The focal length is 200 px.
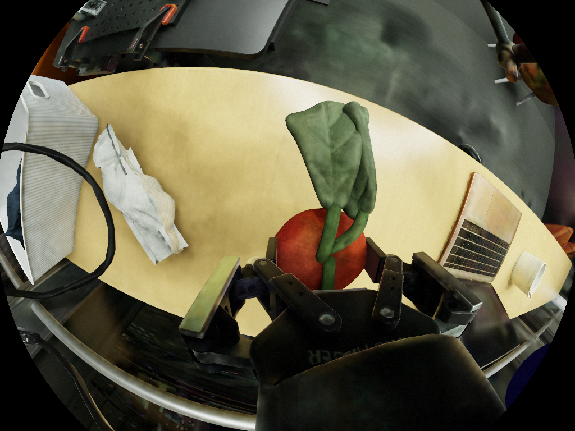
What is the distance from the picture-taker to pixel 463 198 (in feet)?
0.901

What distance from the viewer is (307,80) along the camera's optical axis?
85.6 centimetres

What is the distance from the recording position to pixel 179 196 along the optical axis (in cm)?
27.3

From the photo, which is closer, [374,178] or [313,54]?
[374,178]

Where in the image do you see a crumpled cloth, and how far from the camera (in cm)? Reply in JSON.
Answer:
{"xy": [153, 221], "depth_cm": 21.8}

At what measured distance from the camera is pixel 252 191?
10.71 inches

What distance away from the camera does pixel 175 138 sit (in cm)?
24.7

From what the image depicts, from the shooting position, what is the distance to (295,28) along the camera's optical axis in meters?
0.753

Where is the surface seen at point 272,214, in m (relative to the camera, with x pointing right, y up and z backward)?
(-0.022, 0.002, -0.282)

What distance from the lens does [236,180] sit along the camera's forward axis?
0.877 ft

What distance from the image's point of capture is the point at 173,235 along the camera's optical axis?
0.243 meters

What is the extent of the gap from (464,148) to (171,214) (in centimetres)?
148.0

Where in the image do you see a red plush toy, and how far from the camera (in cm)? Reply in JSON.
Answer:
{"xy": [309, 237], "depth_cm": 13.8}

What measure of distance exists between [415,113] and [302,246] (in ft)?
3.963

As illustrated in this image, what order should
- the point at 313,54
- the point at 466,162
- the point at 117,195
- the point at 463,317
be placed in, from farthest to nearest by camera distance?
the point at 313,54, the point at 466,162, the point at 117,195, the point at 463,317

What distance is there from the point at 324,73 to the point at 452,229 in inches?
36.91

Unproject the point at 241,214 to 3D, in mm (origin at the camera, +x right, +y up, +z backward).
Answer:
(-65, 2, -282)

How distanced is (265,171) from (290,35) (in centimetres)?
103.1

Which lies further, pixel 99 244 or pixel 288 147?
pixel 99 244
